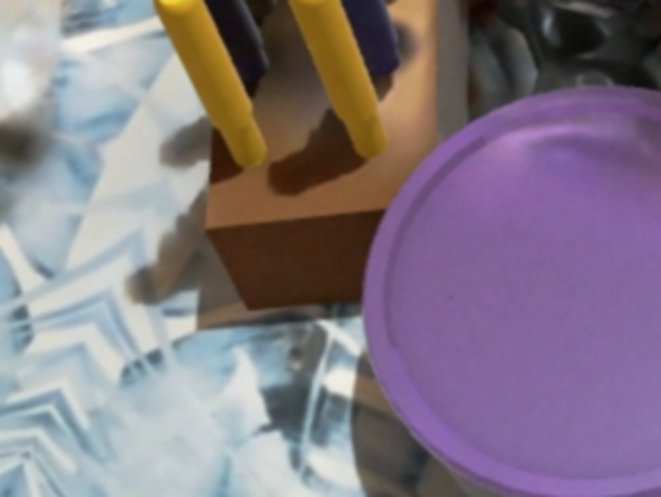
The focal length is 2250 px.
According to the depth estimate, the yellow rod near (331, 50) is 0.709 meters from the camera.
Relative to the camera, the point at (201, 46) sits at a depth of 0.712 meters.
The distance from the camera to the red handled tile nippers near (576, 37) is 0.837 meters.
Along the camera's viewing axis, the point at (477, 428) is 0.717 meters out.
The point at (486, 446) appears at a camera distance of 0.714 meters.
